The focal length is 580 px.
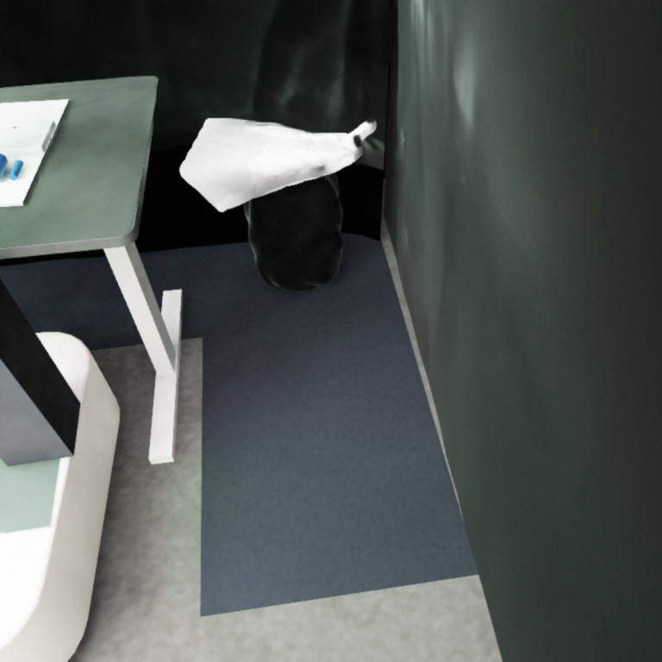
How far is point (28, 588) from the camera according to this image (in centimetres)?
110.6

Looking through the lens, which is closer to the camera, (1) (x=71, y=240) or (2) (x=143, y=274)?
(1) (x=71, y=240)

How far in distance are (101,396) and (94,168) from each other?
0.618 meters

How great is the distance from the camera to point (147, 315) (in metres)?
1.558

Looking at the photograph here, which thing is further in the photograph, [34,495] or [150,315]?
[150,315]

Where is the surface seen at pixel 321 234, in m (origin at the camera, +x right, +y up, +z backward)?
(-0.028, 0.296, -1.773)

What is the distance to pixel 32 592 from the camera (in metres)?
1.101

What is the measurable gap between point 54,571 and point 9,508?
0.544ft

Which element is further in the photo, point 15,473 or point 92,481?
point 92,481

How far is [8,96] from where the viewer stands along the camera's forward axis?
4.473 ft

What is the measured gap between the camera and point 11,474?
1.261 meters

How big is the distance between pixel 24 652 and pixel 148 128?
3.522 feet

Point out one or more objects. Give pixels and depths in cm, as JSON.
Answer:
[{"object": "white sheet", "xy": [230, 173], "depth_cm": 146.1}]

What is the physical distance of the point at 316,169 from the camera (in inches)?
60.41

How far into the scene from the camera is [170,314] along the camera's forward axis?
1.919m

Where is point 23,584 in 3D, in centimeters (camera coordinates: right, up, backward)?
(-58.7, -48.5, -111.0)

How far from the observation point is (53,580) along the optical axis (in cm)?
115.3

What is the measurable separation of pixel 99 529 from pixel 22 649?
0.341 metres
